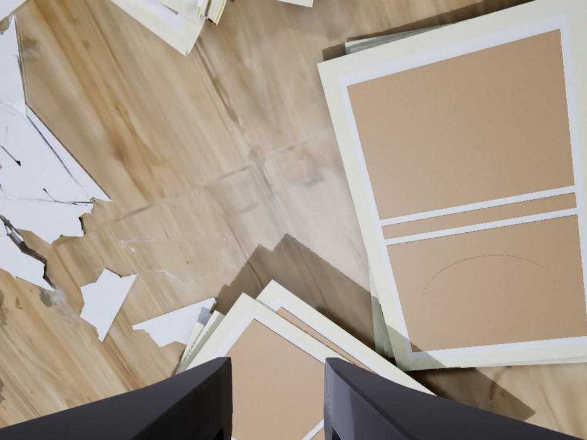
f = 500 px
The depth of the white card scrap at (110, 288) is 47.3 cm.
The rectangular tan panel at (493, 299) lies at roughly 38.5 cm from the camera.
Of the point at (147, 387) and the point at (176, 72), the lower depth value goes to the point at (147, 387).
